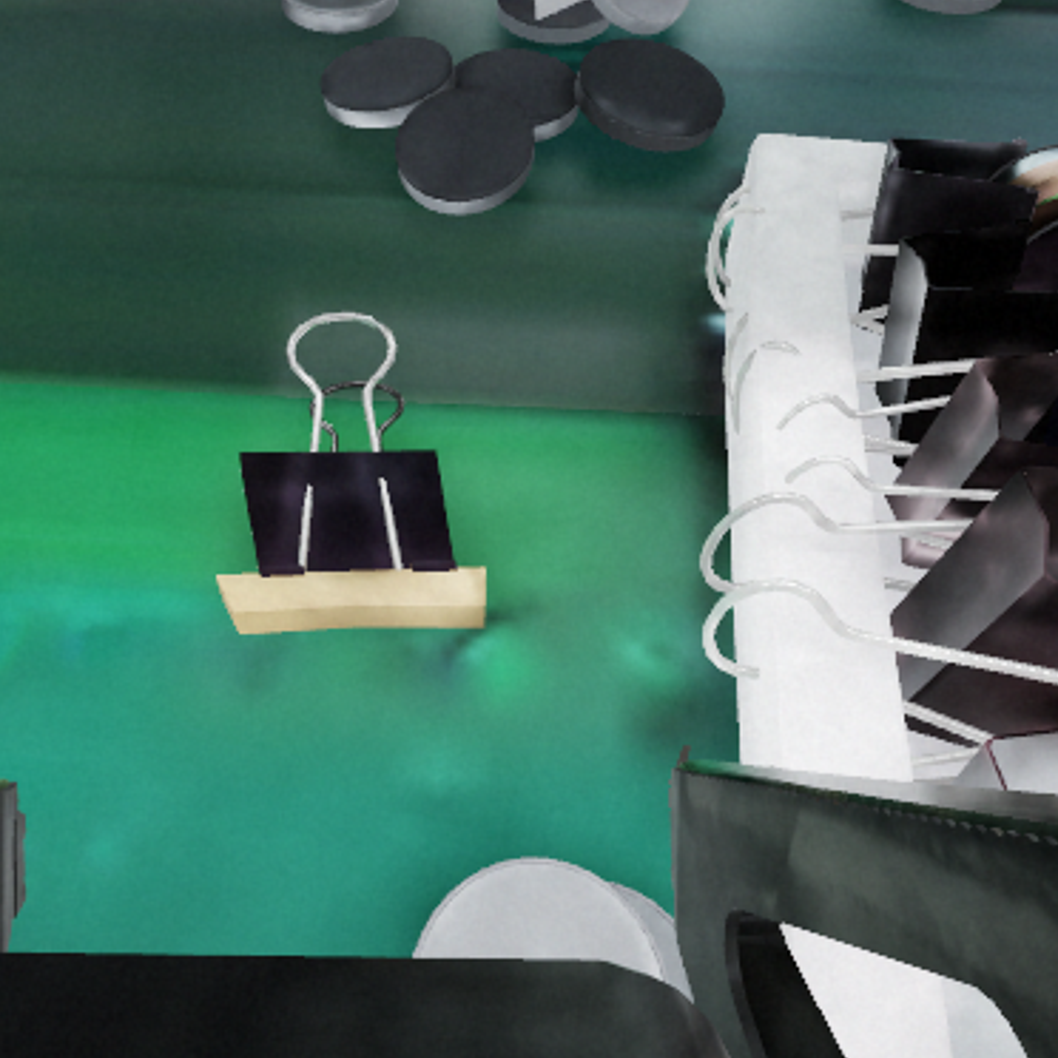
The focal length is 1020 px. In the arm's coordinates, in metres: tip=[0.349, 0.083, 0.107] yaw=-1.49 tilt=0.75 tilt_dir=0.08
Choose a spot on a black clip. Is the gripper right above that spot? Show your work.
Black clip: at (331, 544)
Spot straight below the gripper: (383, 989)
Offset right in the image ≈ -0.012 m
Offset up in the image ≈ 0.076 m
Image right, in the arm's axes = (cos(yaw), sin(yaw)) = (cos(-1.49), sin(-1.49)) = (0.081, -0.997)
Image up, in the arm's axes = (-sin(yaw), cos(yaw)) = (0.997, 0.081)
Move = offset right × image right + offset up × image up = -0.012 × (0.081, -0.997) + 0.076 × (0.997, 0.081) = (0.075, 0.018) m
Target = tip + move = (0.349, 0.083) + (0.075, 0.018) = (0.424, 0.101) m
Distance to move = √(0.075² + 0.018²) = 0.077 m
Lined up (within 0.02 m)? 0.077 ≥ 0.02, so no
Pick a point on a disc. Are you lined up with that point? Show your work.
Disc: at (476, 160)
Spot straight below the gripper: (383, 989)
Offset right in the image ≈ 0.020 m
Offset up in the image ≈ 0.200 m
Image right, in the arm's axes = (cos(yaw), sin(yaw)) = (cos(-1.49), sin(-1.49)) = (0.081, -0.997)
Image up, in the arm's axes = (-sin(yaw), cos(yaw)) = (0.997, 0.081)
Move = offset right × image right + offset up × image up = 0.020 × (0.081, -0.997) + 0.200 × (0.997, 0.081) = (0.201, -0.004) m
Target = tip + move = (0.349, 0.083) + (0.201, -0.004) = (0.550, 0.079) m
Distance to move = √(0.201² + (-0.004)²) = 0.201 m
Lined up (within 0.02 m)? 0.201 ≥ 0.02, so no
